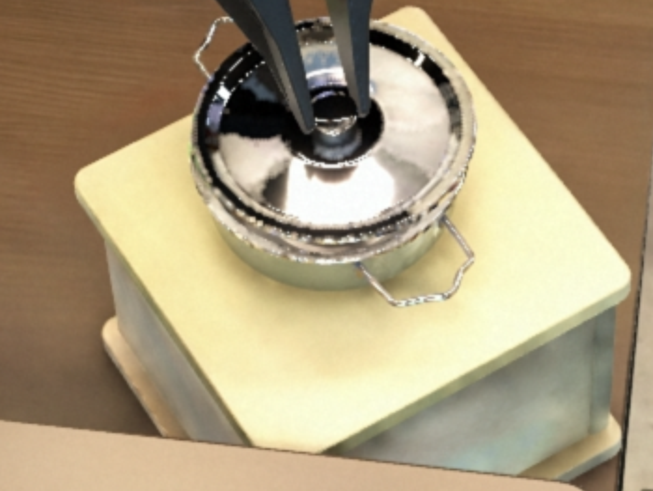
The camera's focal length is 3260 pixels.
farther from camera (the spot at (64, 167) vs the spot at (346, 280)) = spot at (64, 167)
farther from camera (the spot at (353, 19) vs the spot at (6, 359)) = spot at (6, 359)
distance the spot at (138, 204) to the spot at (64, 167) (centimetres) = 15.0
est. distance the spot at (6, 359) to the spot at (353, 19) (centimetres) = 25.4
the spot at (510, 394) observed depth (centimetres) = 116.5
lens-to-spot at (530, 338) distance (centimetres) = 113.0
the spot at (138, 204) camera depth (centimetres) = 117.0
